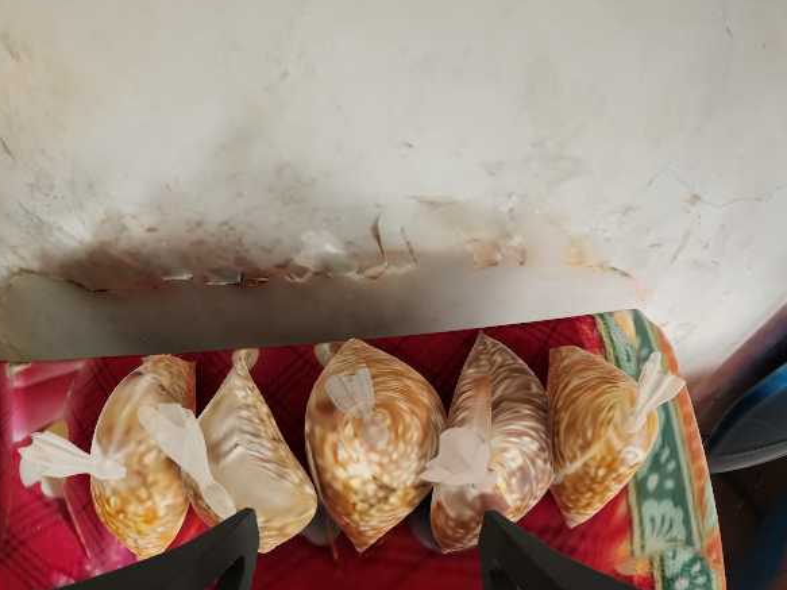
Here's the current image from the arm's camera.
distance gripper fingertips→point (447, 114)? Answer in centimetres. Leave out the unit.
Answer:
27.7
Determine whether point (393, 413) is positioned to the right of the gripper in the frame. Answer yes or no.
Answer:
Yes.
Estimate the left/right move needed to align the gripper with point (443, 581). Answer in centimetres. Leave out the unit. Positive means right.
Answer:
4.6
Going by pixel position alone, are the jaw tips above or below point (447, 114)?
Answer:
Below.
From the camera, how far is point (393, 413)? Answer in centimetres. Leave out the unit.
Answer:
19.4
